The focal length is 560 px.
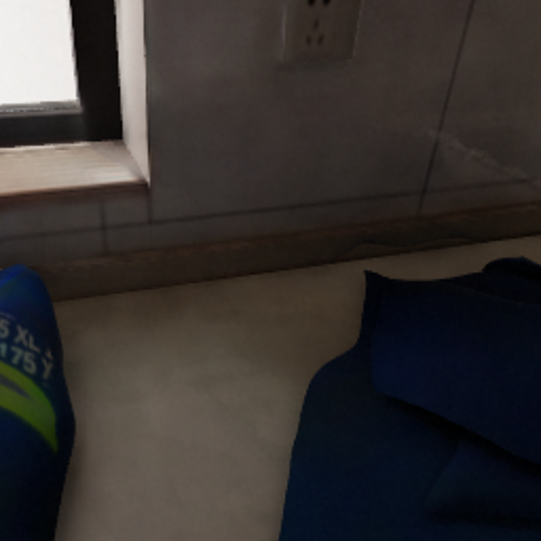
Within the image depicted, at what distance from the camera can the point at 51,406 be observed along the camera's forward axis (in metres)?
0.420

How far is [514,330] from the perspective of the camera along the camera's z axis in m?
0.583

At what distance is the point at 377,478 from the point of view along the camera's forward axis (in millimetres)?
431

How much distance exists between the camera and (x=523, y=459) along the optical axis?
45.8cm

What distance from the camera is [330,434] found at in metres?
0.468

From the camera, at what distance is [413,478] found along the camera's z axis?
0.434 m
